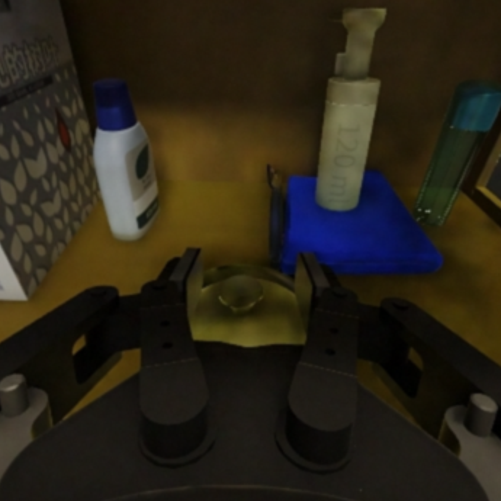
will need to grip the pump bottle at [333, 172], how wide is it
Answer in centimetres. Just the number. 4.4
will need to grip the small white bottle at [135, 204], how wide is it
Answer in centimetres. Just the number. 5.3
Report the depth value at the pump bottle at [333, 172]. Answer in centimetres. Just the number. 33.3
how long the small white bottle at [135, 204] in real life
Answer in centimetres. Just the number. 10.2
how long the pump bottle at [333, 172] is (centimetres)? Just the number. 10.6
